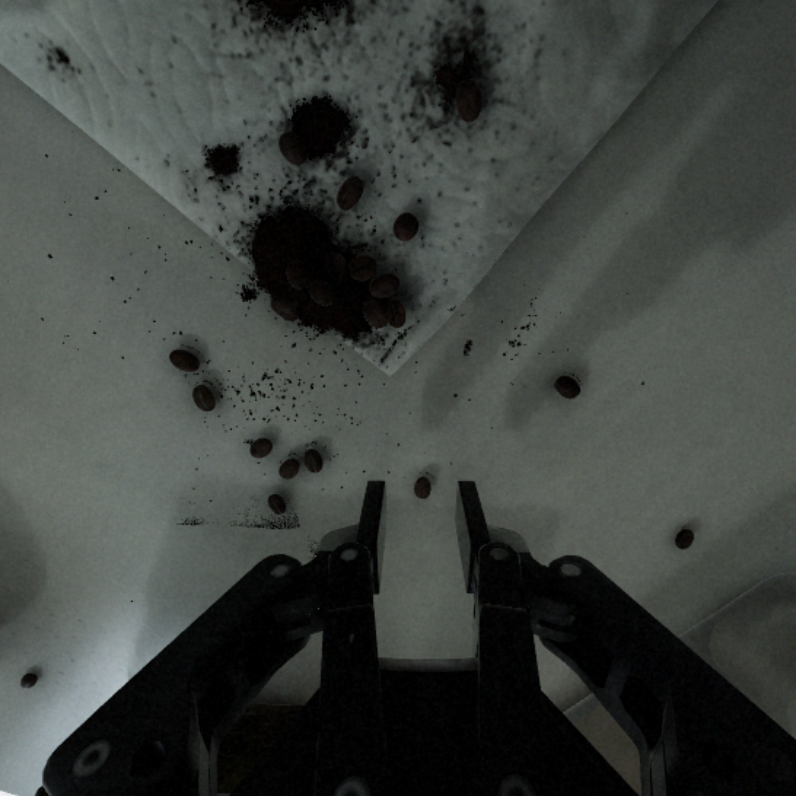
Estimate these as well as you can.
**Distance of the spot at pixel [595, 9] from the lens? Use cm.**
About 11.2 cm

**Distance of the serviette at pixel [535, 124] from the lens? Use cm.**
About 12.3 cm

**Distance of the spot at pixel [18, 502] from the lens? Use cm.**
About 18.2 cm

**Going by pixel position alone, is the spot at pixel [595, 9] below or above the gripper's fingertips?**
Above

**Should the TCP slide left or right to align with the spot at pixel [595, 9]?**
Right

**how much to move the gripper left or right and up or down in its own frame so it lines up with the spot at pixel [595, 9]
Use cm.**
4.9 cm right / 15.7 cm up

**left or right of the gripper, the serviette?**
Right

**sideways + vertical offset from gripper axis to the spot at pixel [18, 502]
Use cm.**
18.7 cm left / 1.4 cm down

